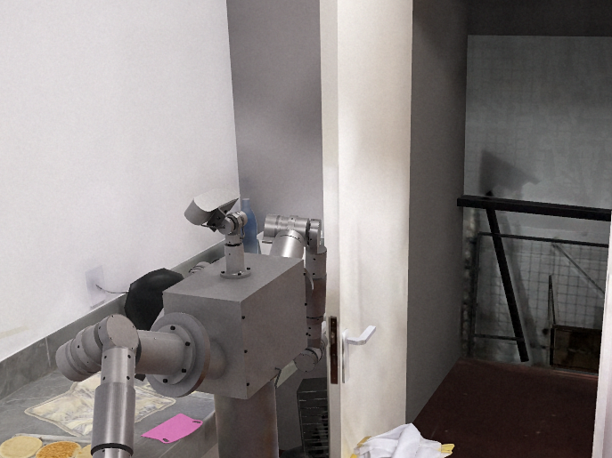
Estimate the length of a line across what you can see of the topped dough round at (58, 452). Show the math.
Actual span ≈ 10.3 cm
Opposite edges: (36, 452), (77, 452)
Apparent span = 77 - 36 = 41 px
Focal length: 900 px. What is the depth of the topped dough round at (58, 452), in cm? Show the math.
Depth = focal length × actual span / apparent span = 900 × 10.3 / 41 = 226.1 cm
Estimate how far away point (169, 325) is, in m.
1.759
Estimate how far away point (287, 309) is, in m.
1.962
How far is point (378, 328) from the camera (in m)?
3.165
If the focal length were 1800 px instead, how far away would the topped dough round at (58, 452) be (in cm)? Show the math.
Depth = focal length × actual span / apparent span = 1800 × 10.3 / 41 = 452.2 cm
